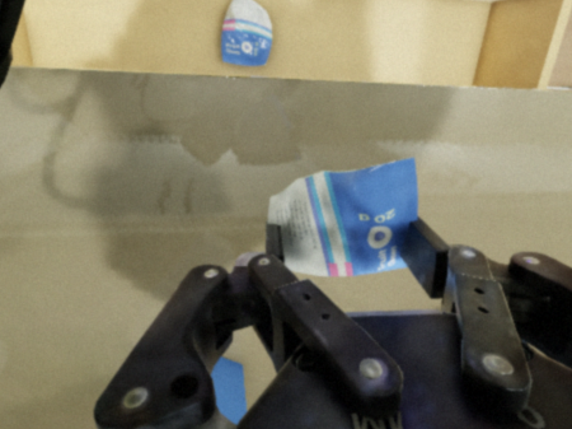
Query: What's the range from the camera to the snack pouch near column 248, row 19?
[A] 14.0 inches
[B] 27.3 inches
[C] 53.4 inches
Result: A
Query: What's the range from the camera to the surface at column 295, row 64?
[A] 148.7 inches
[B] 70.1 inches
[C] 33.0 inches
[D] 15.6 inches
Result: D
Query: What's the range from the camera to the surface at column 71, row 0?
[A] 23.1 inches
[B] 7.0 inches
[C] 12.7 inches
Result: C
Query: What's the range from the camera to the surface at column 406, row 176?
[A] 5.2 inches
[B] 2.8 inches
Result: A
